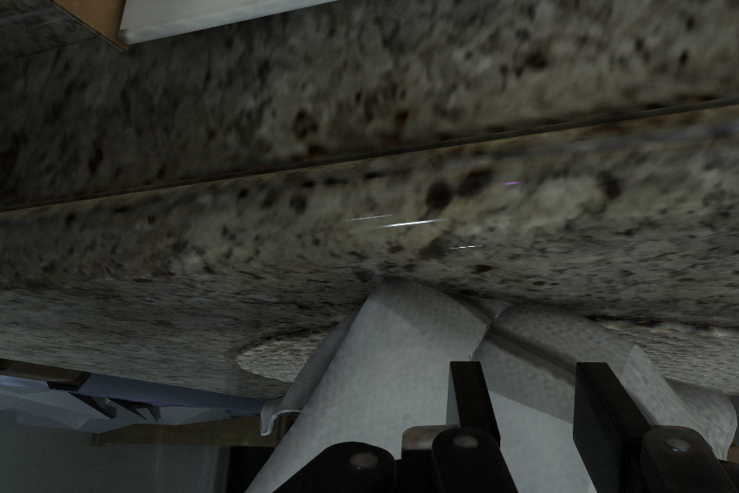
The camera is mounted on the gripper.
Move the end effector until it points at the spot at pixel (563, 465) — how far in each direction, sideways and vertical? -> 2.2 cm to the right, 4.7 cm down
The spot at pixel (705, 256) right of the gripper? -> yes
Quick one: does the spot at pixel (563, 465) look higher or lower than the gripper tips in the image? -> lower
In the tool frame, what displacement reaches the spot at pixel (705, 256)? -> 6.3 cm to the right, 2.4 cm up, 4.8 cm forward
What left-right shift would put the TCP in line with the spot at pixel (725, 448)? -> 9.8 cm to the right
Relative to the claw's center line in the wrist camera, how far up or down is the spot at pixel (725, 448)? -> 6.6 cm down
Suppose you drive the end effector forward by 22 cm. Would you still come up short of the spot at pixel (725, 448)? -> no
